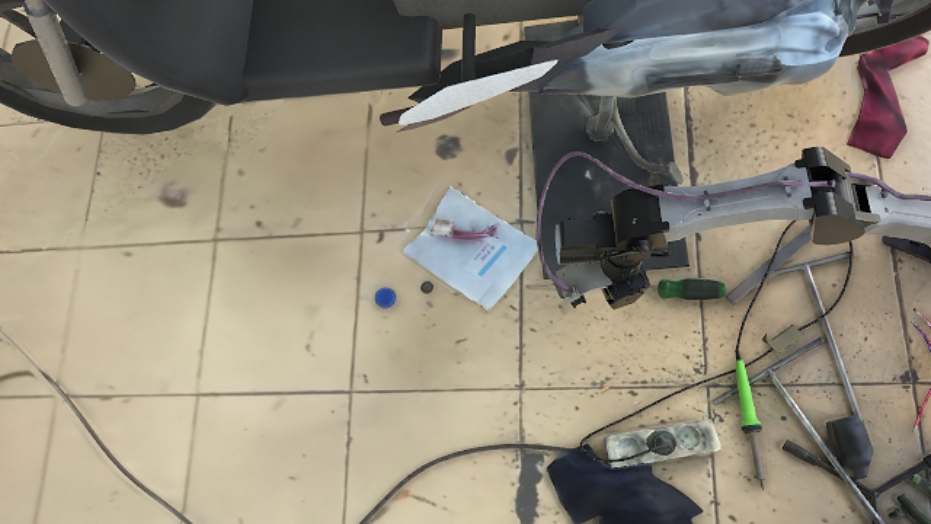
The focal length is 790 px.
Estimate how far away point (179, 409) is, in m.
1.438
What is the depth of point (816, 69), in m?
1.057
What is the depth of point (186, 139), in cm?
162.2
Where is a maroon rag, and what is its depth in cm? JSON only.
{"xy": [873, 70], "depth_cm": 134.4}
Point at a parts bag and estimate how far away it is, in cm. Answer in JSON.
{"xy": [450, 235], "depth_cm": 138.8}
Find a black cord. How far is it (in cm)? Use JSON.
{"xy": [778, 344], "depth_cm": 124.2}
